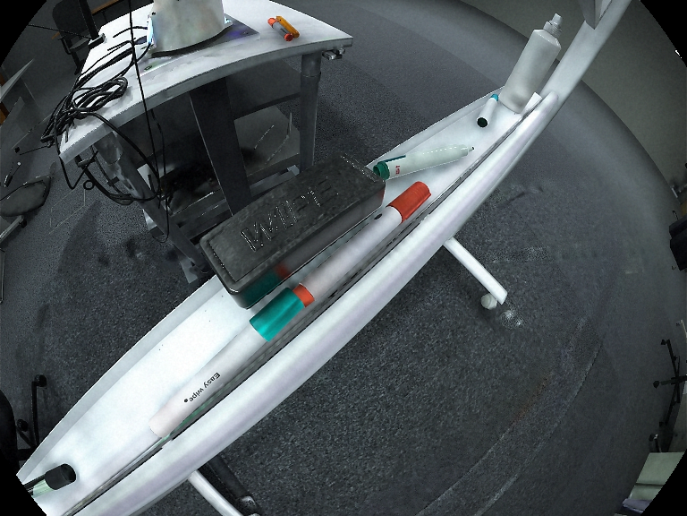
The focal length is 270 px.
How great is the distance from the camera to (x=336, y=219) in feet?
0.539

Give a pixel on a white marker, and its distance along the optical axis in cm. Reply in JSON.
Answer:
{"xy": [164, 425], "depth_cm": 12.3}

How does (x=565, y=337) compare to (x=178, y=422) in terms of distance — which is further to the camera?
(x=565, y=337)

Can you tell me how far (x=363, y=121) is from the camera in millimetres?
1406

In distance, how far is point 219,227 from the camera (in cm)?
15.9

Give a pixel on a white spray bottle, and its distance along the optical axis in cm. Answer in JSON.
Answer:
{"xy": [513, 98], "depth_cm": 31.5}

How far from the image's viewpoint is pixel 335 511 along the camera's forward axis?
65.5 centimetres

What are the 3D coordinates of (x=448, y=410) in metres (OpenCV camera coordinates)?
(0.392, 0.569, 0.848)

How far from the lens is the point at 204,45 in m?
0.354

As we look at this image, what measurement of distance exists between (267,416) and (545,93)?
120.5cm

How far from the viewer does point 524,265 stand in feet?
3.752

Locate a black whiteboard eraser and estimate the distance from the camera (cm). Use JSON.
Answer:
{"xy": [279, 236], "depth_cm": 15.8}

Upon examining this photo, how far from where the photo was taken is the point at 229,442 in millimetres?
124

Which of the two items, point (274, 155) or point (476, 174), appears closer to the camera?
point (476, 174)

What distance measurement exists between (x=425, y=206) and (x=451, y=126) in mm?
142

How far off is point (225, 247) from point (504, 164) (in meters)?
0.268

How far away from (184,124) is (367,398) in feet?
3.249

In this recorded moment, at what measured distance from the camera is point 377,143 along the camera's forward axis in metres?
1.338

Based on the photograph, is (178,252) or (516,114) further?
(178,252)

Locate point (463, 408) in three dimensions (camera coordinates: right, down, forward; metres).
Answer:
(0.460, 0.576, 0.853)
